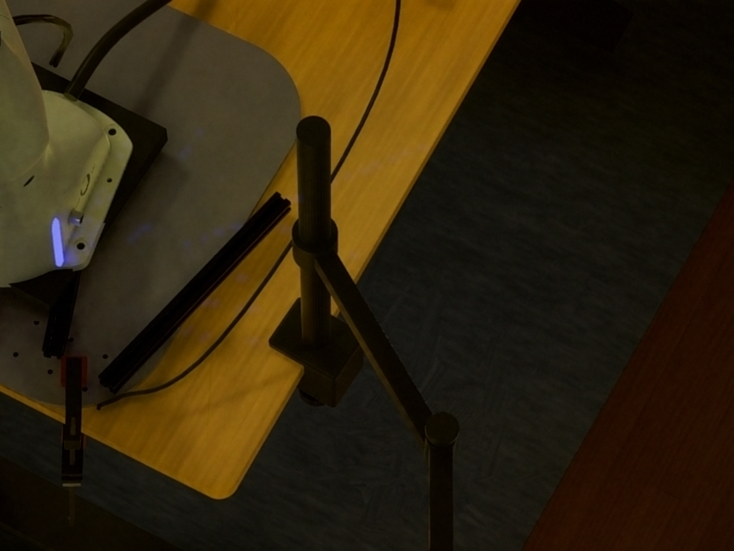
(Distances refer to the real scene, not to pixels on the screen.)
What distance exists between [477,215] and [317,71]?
2.679 ft

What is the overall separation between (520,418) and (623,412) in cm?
14.5

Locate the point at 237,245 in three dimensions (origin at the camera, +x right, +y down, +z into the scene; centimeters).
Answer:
(-13.2, -3.0, 214.3)

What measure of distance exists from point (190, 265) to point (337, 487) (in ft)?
2.559

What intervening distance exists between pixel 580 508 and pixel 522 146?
0.560 meters

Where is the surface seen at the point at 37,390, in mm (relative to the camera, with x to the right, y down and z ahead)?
(-326, 114, 2083)

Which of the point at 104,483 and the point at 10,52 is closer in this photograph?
the point at 10,52

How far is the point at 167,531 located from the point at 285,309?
30.55 inches

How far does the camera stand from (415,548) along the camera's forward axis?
2.821 meters

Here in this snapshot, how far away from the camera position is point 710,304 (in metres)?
2.994

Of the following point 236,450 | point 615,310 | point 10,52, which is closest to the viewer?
point 10,52

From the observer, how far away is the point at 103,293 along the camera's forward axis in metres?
2.132

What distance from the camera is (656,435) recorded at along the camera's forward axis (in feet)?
9.533

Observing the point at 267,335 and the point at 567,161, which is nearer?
the point at 267,335

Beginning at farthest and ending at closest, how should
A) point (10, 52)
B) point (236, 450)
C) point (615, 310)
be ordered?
point (615, 310) > point (236, 450) > point (10, 52)

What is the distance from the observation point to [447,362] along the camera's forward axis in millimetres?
2938

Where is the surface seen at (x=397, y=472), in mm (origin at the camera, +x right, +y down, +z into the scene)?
(42, 268, 2867)

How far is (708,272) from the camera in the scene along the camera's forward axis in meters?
3.015

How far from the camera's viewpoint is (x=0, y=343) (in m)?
2.105

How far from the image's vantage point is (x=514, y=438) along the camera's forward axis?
2892 millimetres

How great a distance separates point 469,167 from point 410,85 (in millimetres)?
824

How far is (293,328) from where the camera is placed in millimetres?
2113

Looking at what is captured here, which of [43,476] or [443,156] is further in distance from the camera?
[443,156]
